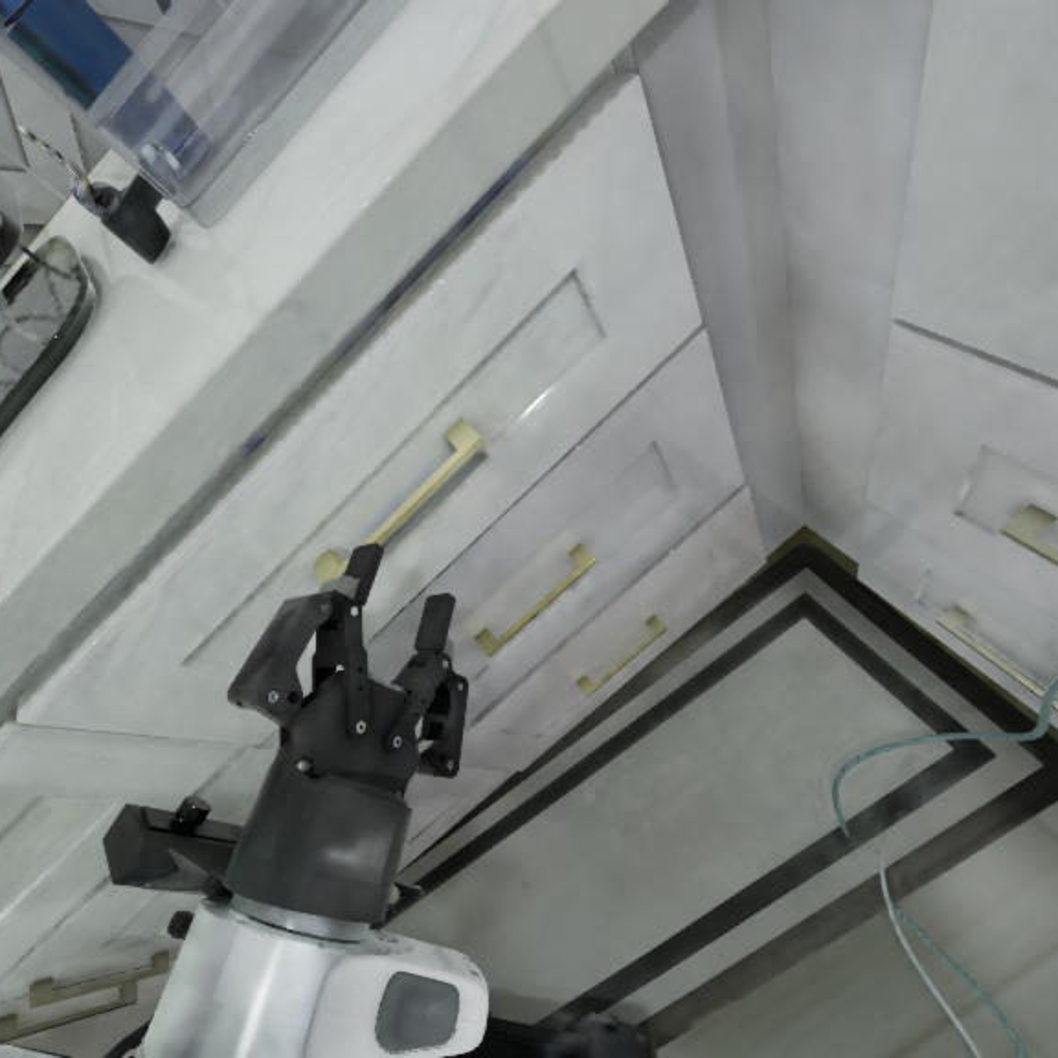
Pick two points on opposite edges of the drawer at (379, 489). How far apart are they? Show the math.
True span ~ 51.7 cm
Opposite edges: (146, 734), (668, 187)
Span in the image = sqrt((668 - 146)**2 + (734 - 187)**2) = 756 px
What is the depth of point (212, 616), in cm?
36.3
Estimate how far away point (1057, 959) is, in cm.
63.6
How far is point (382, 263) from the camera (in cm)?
26.6
